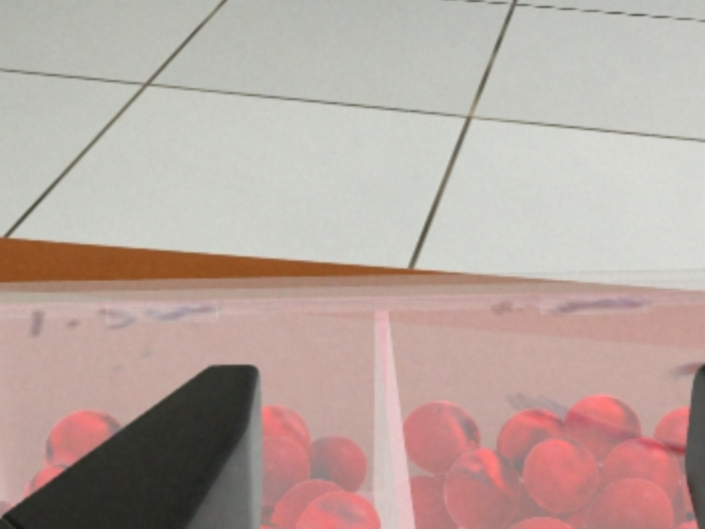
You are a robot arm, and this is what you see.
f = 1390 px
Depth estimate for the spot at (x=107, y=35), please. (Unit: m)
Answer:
approximately 1.40 meters
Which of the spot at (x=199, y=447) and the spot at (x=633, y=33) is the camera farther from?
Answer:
the spot at (x=633, y=33)
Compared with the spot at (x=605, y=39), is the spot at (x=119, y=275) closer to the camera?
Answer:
yes
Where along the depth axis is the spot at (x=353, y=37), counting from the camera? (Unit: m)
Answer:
approximately 1.40 meters
